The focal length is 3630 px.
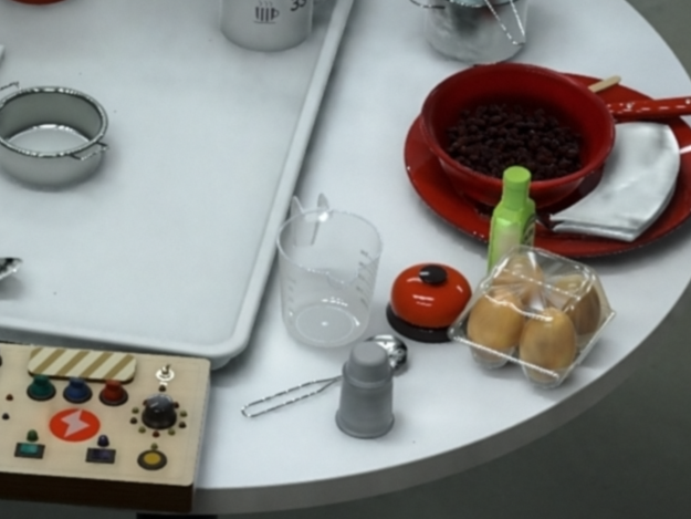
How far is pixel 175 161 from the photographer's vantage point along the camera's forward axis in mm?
3050

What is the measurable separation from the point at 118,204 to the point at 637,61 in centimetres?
51.0

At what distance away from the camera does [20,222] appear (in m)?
2.97

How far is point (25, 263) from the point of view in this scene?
9.614ft

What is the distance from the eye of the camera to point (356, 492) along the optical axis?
2.77 metres

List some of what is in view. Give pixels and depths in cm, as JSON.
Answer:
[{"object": "wooden busy board", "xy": [34, 437], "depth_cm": 272.2}, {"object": "clear measuring cup", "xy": [318, 240], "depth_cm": 288.9}]

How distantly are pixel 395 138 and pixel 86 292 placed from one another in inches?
13.46

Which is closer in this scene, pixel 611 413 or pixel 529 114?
pixel 529 114

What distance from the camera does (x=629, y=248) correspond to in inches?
116.44

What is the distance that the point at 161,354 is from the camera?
110.90 inches

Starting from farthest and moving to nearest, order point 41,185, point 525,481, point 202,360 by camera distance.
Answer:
1. point 525,481
2. point 41,185
3. point 202,360

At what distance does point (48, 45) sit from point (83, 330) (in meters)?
0.43

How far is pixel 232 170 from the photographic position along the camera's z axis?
304.4 centimetres

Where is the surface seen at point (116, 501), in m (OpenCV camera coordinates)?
(-0.171, 0.180, 2.707)

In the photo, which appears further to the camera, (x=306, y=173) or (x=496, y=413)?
(x=306, y=173)

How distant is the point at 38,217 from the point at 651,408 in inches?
46.29

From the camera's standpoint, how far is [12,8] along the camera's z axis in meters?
3.22

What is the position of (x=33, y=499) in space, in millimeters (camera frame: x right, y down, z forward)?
(-233, 179, 2711)
